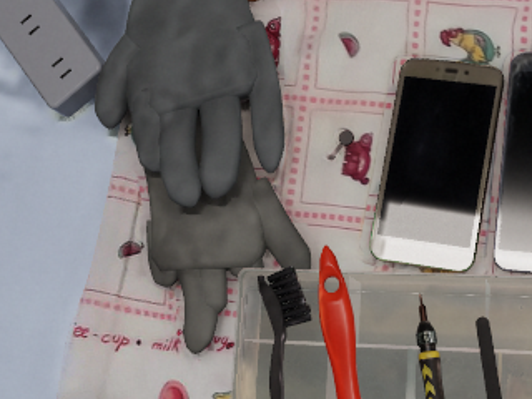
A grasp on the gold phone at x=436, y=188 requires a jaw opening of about 7.4 centimeters.
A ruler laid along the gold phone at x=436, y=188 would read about 14.9 centimeters.
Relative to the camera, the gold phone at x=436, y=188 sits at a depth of 71.2 centimeters.
